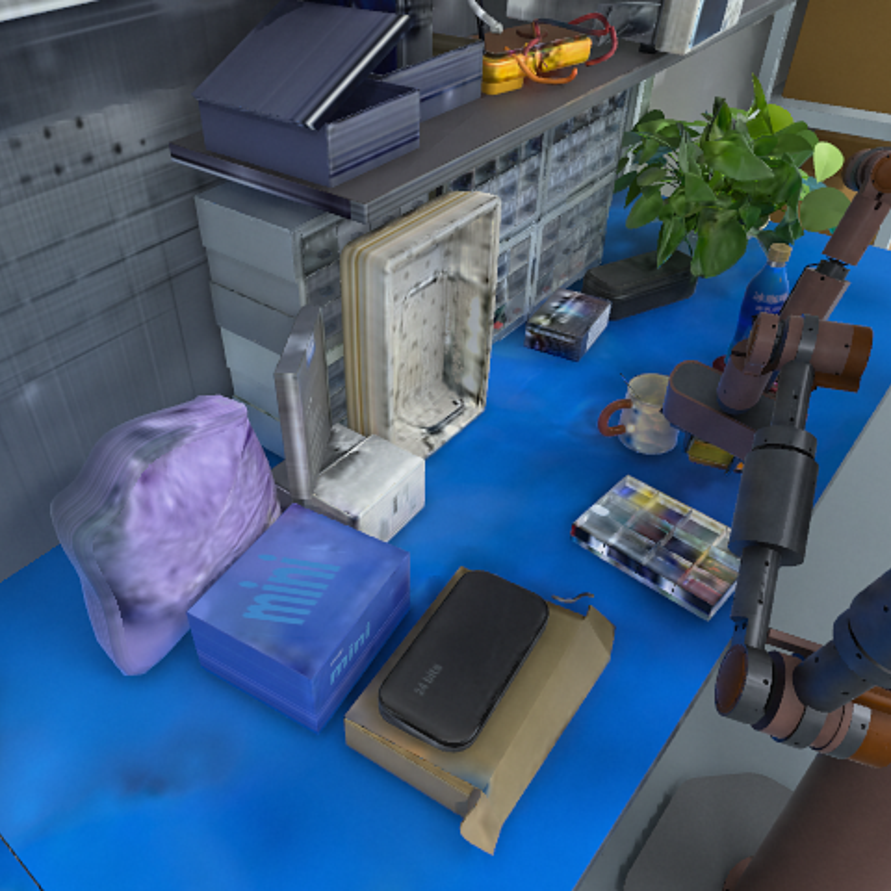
The real width of the small box at column 554, row 322 is roughly 12.6 centimeters.
From the camera's viewpoint, the farther of the bin lid at column 290, row 47 and the green potted plant at column 704, row 227 is the green potted plant.
From the lens, the gray upright box at column 303, row 375 is about 89.8 centimeters away.
Between the purple bag at column 138, row 565 and the small box at column 554, row 322, the nearer to the camera turns out to be the purple bag.
The z-distance from the camera to the white tray at column 427, row 322 is 117.3 centimeters.
